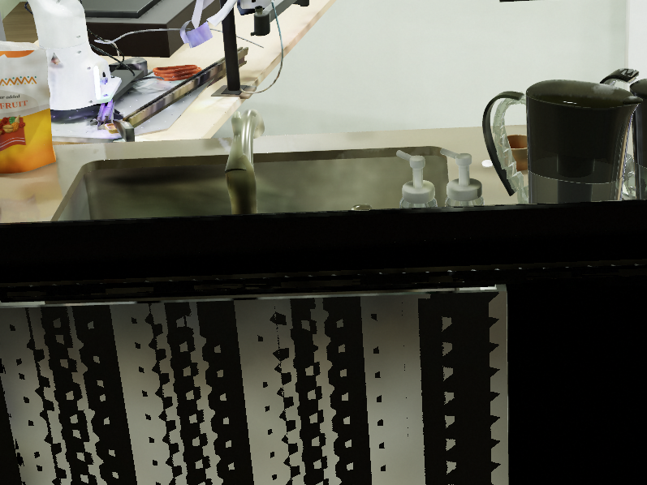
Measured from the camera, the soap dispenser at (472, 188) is 7ft away.
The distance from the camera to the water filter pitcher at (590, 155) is 7ft.
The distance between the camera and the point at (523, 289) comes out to 7ft.
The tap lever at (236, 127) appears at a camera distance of 7ft.
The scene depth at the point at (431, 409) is 7ft.
